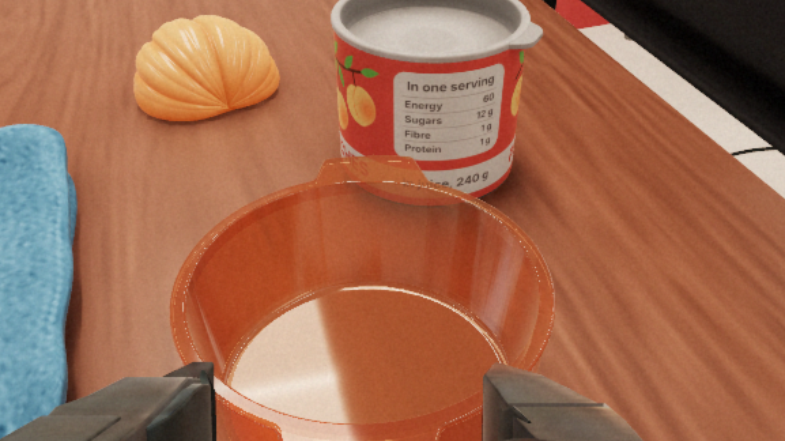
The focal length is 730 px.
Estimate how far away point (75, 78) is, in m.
0.33
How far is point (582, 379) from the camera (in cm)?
19.5
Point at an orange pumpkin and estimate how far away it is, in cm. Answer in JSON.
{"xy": [218, 56], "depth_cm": 29.5}
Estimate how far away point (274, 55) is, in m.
0.34
